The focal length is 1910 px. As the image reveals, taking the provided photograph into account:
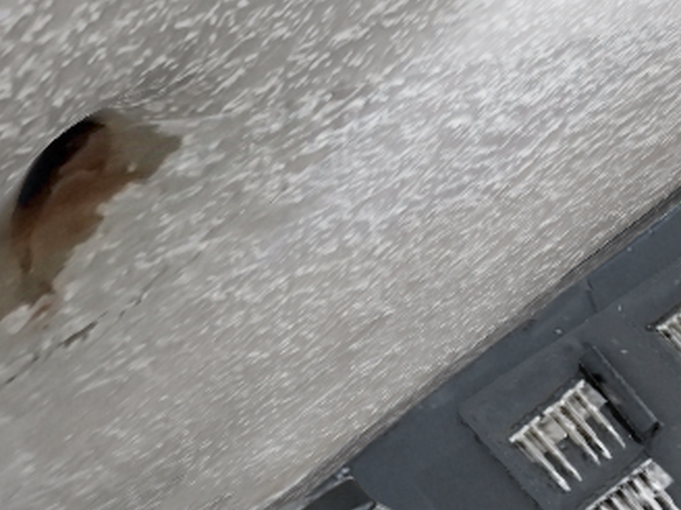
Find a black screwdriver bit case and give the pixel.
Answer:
[679,457]

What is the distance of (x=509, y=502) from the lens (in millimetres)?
798

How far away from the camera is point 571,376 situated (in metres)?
0.81

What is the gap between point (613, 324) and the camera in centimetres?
81.4

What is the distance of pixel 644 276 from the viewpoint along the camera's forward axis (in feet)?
2.70

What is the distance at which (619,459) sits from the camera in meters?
0.79

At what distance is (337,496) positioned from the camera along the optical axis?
62.9 cm

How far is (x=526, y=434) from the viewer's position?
801 millimetres
